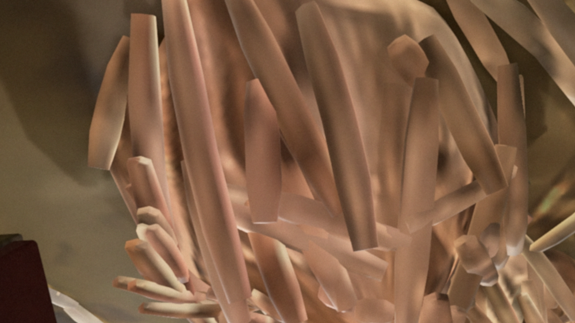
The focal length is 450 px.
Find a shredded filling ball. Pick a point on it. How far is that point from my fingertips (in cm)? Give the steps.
Where the fingertips would meet: at (330, 287), depth: about 7.5 cm
Shredded filling ball: at (372, 135), depth: about 5.1 cm
Ahead = object depth - fingertip depth = 5.1 - 7.5 = -2.4 cm
Right of the fingertips: about 0.5 cm
Down from the fingertips: about -2.2 cm
Total distance = sqrt(ahead^2 + right^2 + down^2) = sqrt((-2.4)^2 + 0.5^2 + (-2.2)^2) = 3.3 cm
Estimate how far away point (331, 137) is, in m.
0.04
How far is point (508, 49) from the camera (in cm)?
6.6
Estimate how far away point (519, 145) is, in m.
0.06
